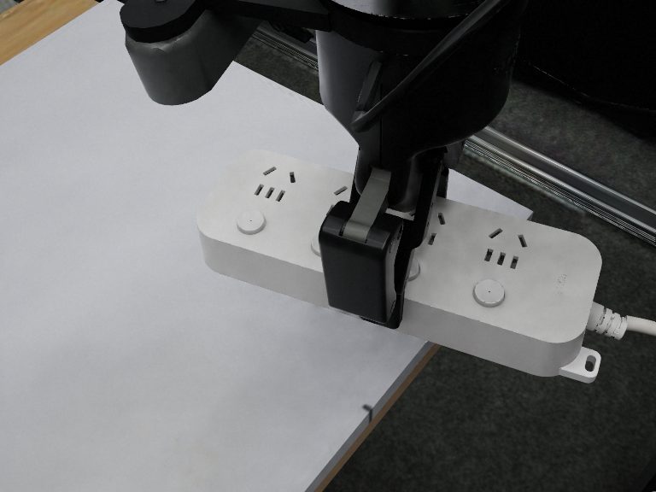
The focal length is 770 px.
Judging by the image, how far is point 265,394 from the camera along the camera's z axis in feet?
1.715

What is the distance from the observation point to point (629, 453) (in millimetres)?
1193

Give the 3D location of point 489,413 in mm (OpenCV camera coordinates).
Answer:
(258, 269, 1240)

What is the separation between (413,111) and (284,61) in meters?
1.586

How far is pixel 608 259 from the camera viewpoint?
4.667 ft

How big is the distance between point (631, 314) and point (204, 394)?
102.6cm

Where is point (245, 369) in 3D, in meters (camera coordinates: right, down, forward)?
(-0.057, 0.085, 0.535)

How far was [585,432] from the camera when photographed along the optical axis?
121.5 centimetres

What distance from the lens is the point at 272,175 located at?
420 mm

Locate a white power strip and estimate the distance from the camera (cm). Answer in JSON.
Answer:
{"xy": [527, 324], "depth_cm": 35.5}

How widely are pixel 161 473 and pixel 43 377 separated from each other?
11.5 centimetres

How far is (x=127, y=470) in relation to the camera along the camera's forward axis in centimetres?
49.2

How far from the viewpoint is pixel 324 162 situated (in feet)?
2.151

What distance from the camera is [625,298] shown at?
53.87 inches

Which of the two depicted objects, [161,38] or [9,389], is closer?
[161,38]

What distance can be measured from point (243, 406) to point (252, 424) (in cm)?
1.5

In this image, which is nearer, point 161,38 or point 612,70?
point 161,38

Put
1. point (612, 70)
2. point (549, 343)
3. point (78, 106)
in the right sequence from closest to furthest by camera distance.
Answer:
point (549, 343) < point (78, 106) < point (612, 70)

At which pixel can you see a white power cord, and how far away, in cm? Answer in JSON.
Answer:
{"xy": [647, 328], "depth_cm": 36.7}
